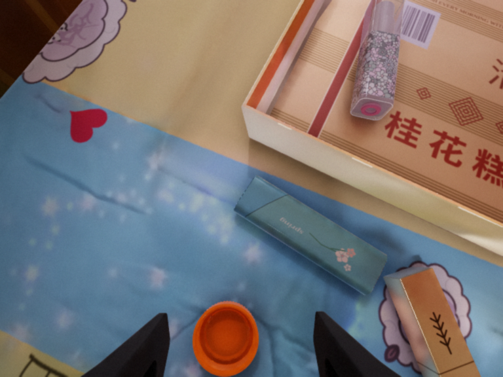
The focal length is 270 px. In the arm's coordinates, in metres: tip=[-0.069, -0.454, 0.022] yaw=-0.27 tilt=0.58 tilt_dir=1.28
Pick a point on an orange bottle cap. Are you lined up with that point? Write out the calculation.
Orange bottle cap: at (220, 351)
Where the gripper would land: (242, 310)
Gap right in the image ≈ -0.010 m
Gap up in the image ≈ -0.020 m
Image right, in the arm's axes = (cos(yaw), sin(yaw)) = (cos(-0.27), sin(-0.27)) = (0.964, -0.267)
Image up, in the arm's axes = (-sin(yaw), cos(yaw)) = (0.267, 0.964)
Move = gap right × image right + gap up × image up = -0.010 × (0.964, -0.267) + (-0.020) × (0.267, 0.964) = (-0.015, -0.017) m
Target = tip + move = (-0.069, -0.454) + (-0.015, -0.017) = (-0.084, -0.471) m
Length of the move = √((-0.015)² + (-0.017)²) = 0.023 m
Lined up (within 0.02 m)? 0.023 ≥ 0.02, so no
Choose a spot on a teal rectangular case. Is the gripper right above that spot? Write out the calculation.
Teal rectangular case: at (262, 204)
Where the gripper would land: (242, 310)
Gap right in the image ≈ 0.012 m
Gap up in the image ≈ 0.052 m
Image right, in the arm's axes = (cos(yaw), sin(yaw)) = (cos(-0.27), sin(-0.27)) = (0.964, -0.267)
Image up, in the arm's axes = (-sin(yaw), cos(yaw)) = (0.267, 0.964)
Move = gap right × image right + gap up × image up = 0.012 × (0.964, -0.267) + 0.052 × (0.267, 0.964) = (0.025, 0.047) m
Target = tip + move = (-0.069, -0.454) + (0.025, 0.047) = (-0.044, -0.407) m
Length of the move = √(0.025² + 0.047²) = 0.053 m
Lined up (within 0.02 m)? 0.053 ≥ 0.02, so no
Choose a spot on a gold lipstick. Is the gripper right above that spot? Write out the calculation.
Gold lipstick: at (450, 356)
Where the gripper would land: (242, 310)
Gap right in the image ≈ 0.095 m
Gap up in the image ≈ -0.019 m
Image right, in the arm's axes = (cos(yaw), sin(yaw)) = (cos(-0.27), sin(-0.27)) = (0.964, -0.267)
Image up, in the arm's axes = (-sin(yaw), cos(yaw)) = (0.267, 0.964)
Move = gap right × image right + gap up × image up = 0.095 × (0.964, -0.267) + (-0.019) × (0.267, 0.964) = (0.087, -0.044) m
Target = tip + move = (-0.069, -0.454) + (0.087, -0.044) = (0.018, -0.498) m
Length of the move = √(0.087² + (-0.044)²) = 0.097 m
Lined up (within 0.02 m)? 0.097 ≥ 0.02, so no
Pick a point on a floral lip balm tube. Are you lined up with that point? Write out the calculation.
Floral lip balm tube: at (379, 62)
Where the gripper would land: (242, 310)
Gap right in the image ≈ 0.079 m
Gap up in the image ≈ 0.132 m
Image right, in the arm's axes = (cos(yaw), sin(yaw)) = (cos(-0.27), sin(-0.27)) = (0.964, -0.267)
Image up, in the arm's axes = (-sin(yaw), cos(yaw)) = (0.267, 0.964)
Move = gap right × image right + gap up × image up = 0.079 × (0.964, -0.267) + 0.132 × (0.267, 0.964) = (0.111, 0.106) m
Target = tip + move = (-0.069, -0.454) + (0.111, 0.106) = (0.042, -0.348) m
Length of the move = √(0.111² + 0.106²) = 0.153 m
Lined up (within 0.02 m)? 0.153 ≥ 0.02, so no
